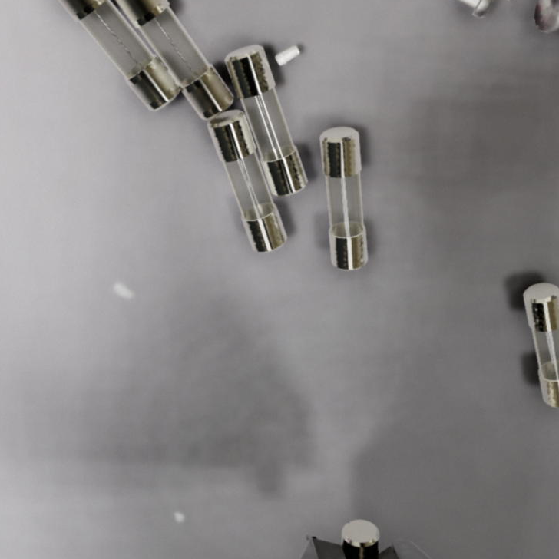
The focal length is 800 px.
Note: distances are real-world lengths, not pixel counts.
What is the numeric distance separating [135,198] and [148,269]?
1.1cm

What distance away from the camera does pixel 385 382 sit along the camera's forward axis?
127 millimetres

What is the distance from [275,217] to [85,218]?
28mm

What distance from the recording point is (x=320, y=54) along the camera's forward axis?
102mm

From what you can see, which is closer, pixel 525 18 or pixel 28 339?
pixel 525 18

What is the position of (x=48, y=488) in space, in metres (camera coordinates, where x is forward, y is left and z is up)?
(0.139, 0.039, -0.036)

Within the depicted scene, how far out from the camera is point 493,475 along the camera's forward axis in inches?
5.31

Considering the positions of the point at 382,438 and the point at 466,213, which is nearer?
the point at 466,213

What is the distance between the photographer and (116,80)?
104 millimetres

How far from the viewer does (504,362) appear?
0.124 metres

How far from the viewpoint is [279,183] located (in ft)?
0.341

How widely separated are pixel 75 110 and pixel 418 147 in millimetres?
46

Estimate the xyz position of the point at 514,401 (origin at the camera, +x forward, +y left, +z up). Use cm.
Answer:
(12.7, -3.7, -1.9)

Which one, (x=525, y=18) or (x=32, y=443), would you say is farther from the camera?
(x=32, y=443)

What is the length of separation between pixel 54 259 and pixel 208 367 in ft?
0.095

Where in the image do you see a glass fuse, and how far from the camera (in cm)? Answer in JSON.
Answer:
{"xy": [172, 36], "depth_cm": 9.5}

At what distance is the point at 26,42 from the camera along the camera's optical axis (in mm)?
100

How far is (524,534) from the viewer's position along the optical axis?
0.462ft
